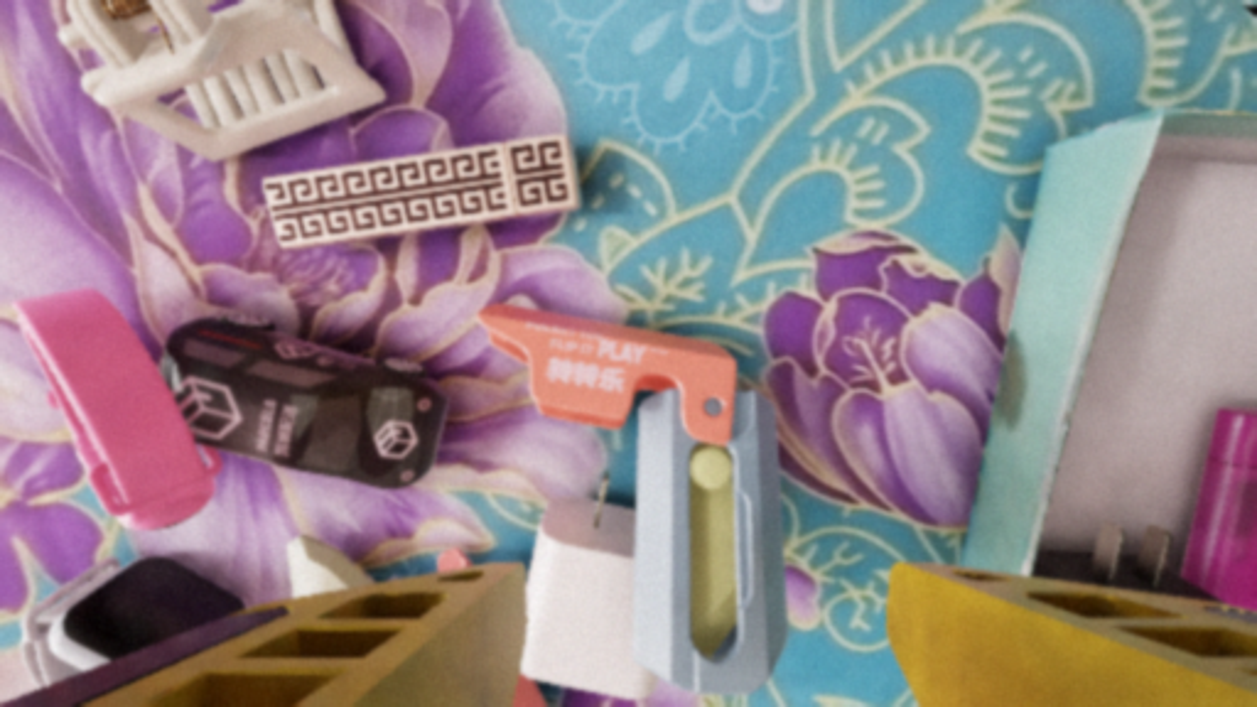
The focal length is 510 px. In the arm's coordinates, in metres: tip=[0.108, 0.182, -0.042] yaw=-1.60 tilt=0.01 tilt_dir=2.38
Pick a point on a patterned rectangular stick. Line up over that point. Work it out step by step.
Patterned rectangular stick: pixel (492, 192)
Going straight down, the gripper lands at: (683, 491)
Gap right in the image ≈ -0.049 m
Gap up in the image ≈ 0.073 m
Image right, in the arm's axes = (cos(yaw), sin(yaw)) = (cos(-1.60), sin(-1.60)) = (-0.029, -1.000)
Image up, in the arm's axes = (-sin(yaw), cos(yaw)) = (1.000, -0.029)
Move = gap right * image right + gap up * image up = -0.049 * (-0.029, -1.000) + 0.073 * (1.000, -0.029) = (0.074, 0.047) m
New position = tip + move = (0.108, 0.182) + (0.074, 0.047) = (0.182, 0.229) m
Length of the move = sqrt(0.074^2 + 0.047^2) = 0.088 m
Lined up already (within 0.02 m)? 0.088 >= 0.02, so no
